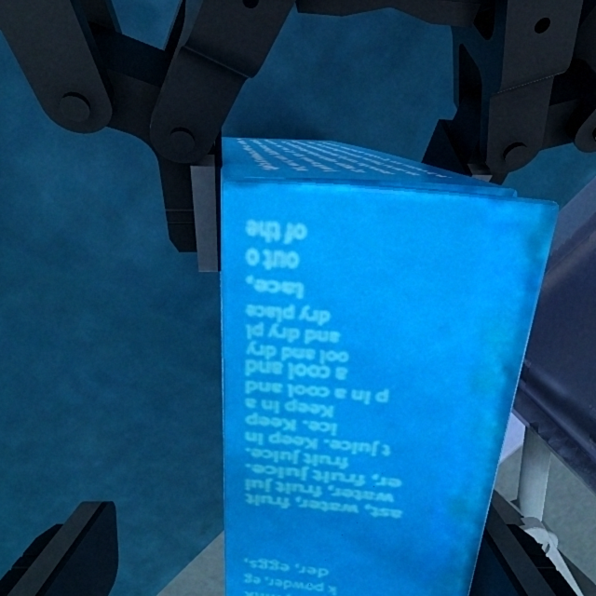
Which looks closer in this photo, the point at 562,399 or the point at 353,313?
the point at 353,313

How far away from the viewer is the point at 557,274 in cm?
45.6

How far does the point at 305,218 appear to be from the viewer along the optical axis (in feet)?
0.261

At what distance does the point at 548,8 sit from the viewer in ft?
0.249

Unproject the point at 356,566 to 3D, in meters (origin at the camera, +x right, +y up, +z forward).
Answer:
(0.013, -0.059, 0.105)

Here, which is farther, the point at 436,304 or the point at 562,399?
the point at 562,399

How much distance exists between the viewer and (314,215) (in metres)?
0.079

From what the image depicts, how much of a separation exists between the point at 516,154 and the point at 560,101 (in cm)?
1.4

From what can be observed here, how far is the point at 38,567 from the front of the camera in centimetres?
9.2

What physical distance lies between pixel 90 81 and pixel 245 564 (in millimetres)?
104

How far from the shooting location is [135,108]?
0.092m

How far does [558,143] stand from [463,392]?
2.57 inches

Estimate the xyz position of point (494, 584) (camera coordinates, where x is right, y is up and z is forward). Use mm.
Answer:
(40, -58, 96)

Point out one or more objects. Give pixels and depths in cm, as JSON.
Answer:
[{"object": "blue snack box", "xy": [338, 481], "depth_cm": 9.8}]

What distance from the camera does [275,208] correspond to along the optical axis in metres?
0.079

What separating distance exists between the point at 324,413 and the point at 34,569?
0.063 m

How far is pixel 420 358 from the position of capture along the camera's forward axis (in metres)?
0.087

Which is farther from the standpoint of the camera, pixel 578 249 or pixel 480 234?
pixel 578 249
